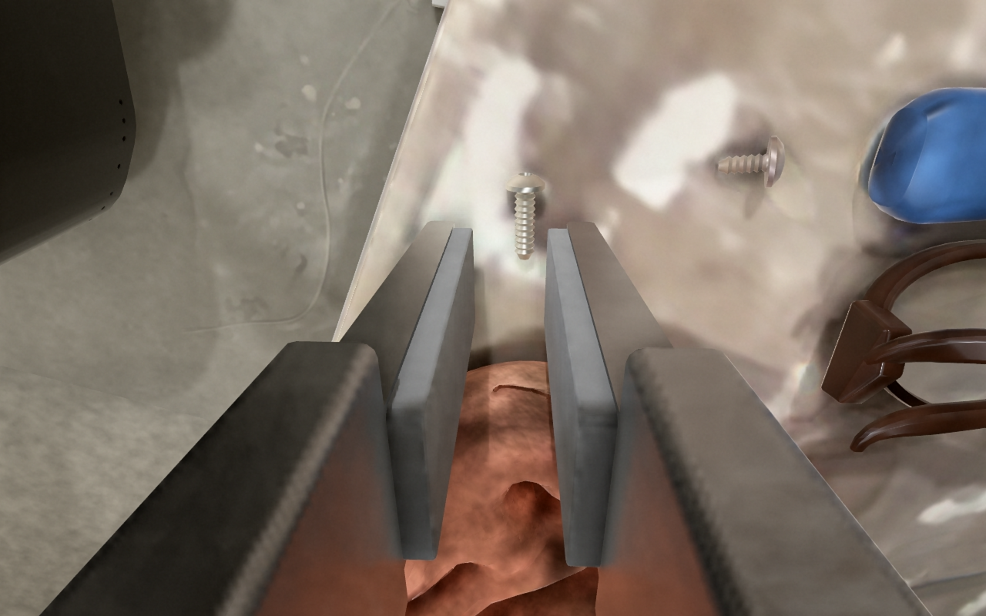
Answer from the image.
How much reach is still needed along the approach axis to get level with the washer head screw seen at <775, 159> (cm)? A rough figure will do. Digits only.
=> 1
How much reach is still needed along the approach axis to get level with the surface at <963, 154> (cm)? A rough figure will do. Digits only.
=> 1
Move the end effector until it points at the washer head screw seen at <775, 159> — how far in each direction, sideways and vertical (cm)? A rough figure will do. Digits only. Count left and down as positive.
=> (-4, -2)
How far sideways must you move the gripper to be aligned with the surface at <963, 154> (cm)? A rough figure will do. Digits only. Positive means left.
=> -7
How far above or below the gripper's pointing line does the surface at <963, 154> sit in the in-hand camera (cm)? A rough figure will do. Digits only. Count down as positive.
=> -2
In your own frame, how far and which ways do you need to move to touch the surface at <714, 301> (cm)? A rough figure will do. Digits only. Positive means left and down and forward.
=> (-4, +1, +2)
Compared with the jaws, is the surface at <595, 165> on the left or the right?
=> right
